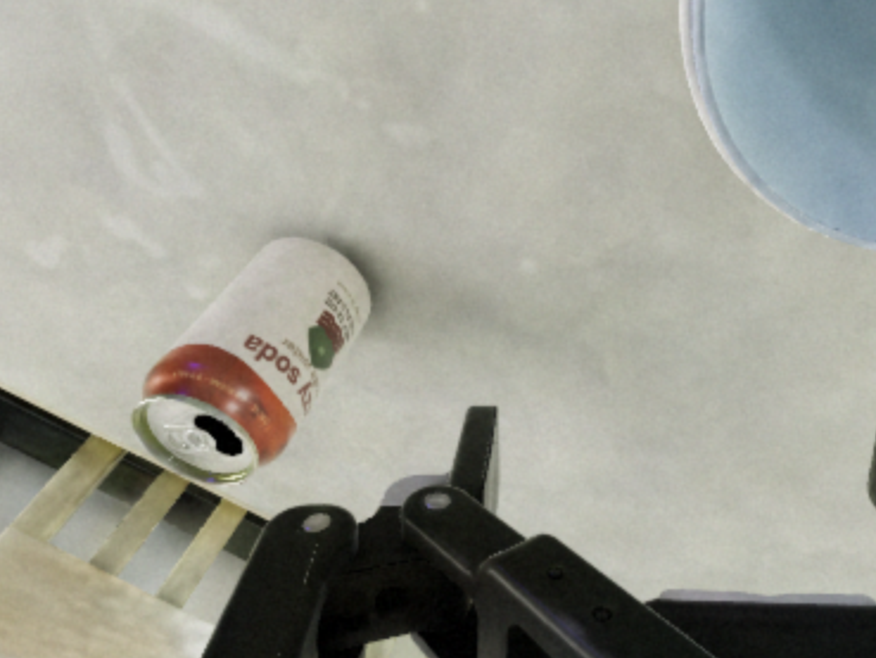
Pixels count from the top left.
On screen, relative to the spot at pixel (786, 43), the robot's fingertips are lower.
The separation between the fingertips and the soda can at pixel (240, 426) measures 18.8 cm.
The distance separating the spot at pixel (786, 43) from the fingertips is 14.5 cm.
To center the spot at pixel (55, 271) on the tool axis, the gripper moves 33.5 cm left and 2.6 cm down.
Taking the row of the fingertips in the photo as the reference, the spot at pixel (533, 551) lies below it.
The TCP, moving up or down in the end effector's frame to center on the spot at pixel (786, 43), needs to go 9.3 cm up.
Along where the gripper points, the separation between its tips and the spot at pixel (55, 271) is 24.1 cm.
